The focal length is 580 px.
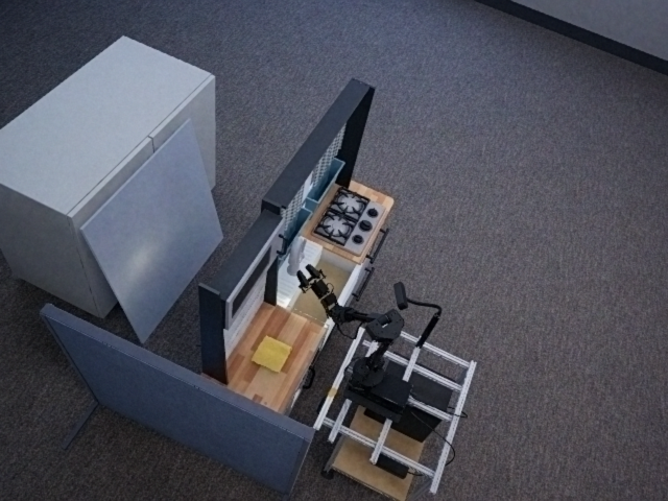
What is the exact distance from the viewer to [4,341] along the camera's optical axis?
2328mm

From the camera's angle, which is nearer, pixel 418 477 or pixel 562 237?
pixel 418 477

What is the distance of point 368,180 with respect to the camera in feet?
10.502

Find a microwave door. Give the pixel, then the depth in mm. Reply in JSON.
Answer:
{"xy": [237, 304], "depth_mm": 1550}

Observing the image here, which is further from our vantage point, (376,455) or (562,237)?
(562,237)

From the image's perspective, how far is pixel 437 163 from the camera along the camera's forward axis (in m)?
3.373

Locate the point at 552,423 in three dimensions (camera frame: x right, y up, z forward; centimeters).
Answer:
(95.3, -75.3, 251.1)

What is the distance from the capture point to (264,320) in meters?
1.983

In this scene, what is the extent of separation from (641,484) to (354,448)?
1267mm

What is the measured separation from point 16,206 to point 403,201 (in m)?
1.881

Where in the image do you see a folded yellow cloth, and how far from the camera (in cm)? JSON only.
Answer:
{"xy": [275, 354], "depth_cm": 190.9}

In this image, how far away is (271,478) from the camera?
2045 mm

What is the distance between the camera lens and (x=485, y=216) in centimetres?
318.2

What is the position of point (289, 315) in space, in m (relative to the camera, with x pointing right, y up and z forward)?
(-0.155, -0.228, 2.011)

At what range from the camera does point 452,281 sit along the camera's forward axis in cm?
287.9

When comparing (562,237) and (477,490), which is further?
(562,237)

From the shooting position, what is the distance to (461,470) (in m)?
2.323

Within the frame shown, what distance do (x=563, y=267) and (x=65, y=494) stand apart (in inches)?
98.90

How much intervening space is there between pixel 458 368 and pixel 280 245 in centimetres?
126.0
